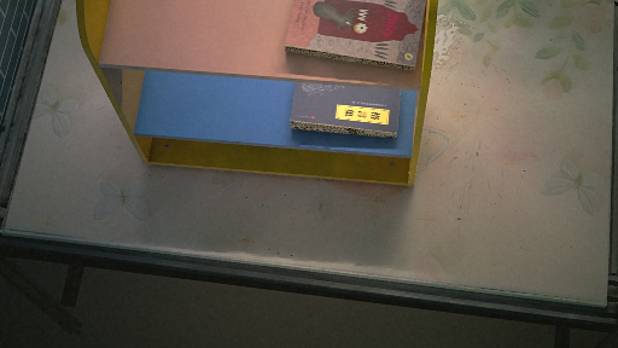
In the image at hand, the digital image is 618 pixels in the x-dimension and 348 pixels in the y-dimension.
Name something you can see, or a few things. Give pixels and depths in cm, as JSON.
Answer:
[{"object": "yellow shelf", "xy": [239, 67], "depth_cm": 149.8}]

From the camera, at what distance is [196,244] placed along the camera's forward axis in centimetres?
182.6

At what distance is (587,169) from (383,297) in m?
0.45

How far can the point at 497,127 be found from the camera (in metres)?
1.89

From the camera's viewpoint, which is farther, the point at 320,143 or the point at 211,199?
the point at 211,199

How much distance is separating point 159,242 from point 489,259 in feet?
1.97

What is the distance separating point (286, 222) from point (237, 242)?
0.10m

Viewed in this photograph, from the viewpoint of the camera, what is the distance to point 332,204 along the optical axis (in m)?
1.84

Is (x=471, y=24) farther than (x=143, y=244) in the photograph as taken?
Yes

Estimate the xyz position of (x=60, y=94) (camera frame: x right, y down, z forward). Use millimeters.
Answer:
(-486, -155, 1952)

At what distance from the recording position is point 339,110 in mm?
1733

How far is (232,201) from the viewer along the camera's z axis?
1.85 metres

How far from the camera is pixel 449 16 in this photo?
1.98 metres

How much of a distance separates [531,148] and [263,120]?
0.51 metres

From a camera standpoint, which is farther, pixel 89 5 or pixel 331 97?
pixel 331 97

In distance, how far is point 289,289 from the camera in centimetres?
187.1

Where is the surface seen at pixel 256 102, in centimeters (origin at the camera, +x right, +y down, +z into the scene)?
(-9.3, -12.7, 176.8)

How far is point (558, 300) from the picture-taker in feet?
5.79
